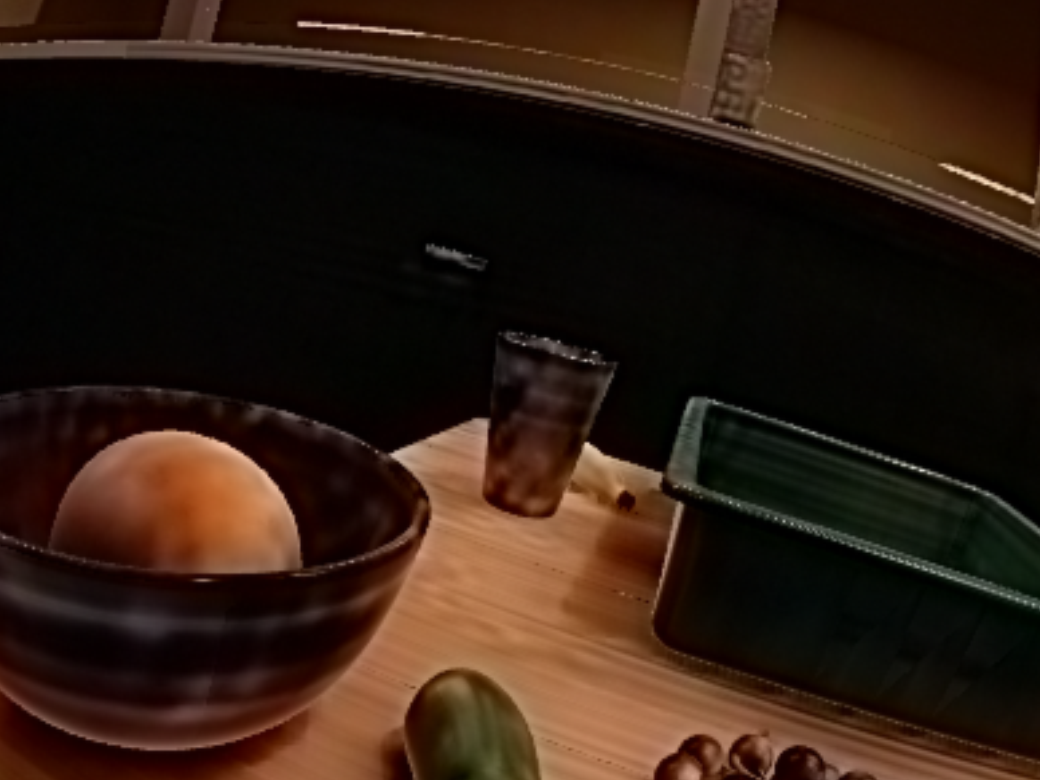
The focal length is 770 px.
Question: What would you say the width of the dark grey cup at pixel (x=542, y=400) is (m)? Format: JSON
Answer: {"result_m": 0.057}

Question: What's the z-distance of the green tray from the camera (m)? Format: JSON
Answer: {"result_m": 0.248}

